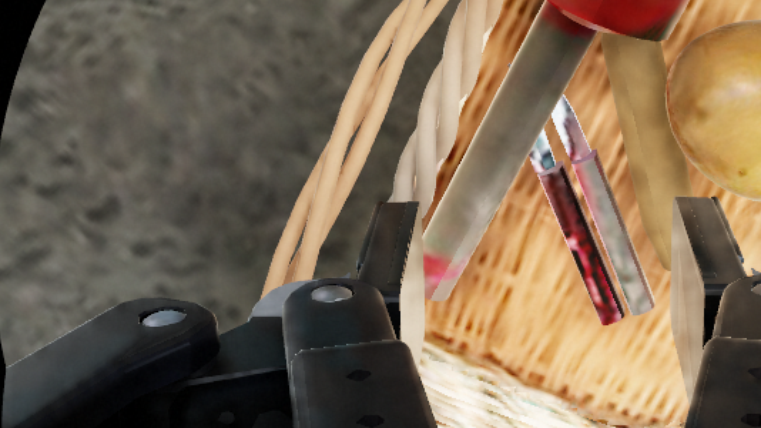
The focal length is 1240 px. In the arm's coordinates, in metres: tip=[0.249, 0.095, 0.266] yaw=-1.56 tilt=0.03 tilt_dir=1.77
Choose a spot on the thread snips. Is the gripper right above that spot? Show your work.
Thread snips: pixel (636, 294)
Where the gripper would land: (559, 8)
Offset right in the picture ≈ 0.029 m
Offset up in the picture ≈ -0.113 m
Picture right, in the arm's axes = (cos(yaw), sin(yaw)) = (cos(-1.56), sin(-1.56)) = (0.011, -1.000)
Picture up, in the arm's axes = (-sin(yaw), cos(yaw)) = (1.000, 0.011)
Move = offset right · picture right + offset up · picture up = 0.029 · (0.011, -1.000) + (-0.113) · (1.000, 0.011) = (-0.113, -0.030) m
Target = tip + move = (0.249, 0.095) + (-0.113, -0.030) = (0.136, 0.065) m
Length of the move = √((-0.113)² + (-0.030)²) = 0.117 m
Lined up (within 0.02 m)? 0.117 ≥ 0.02, so no
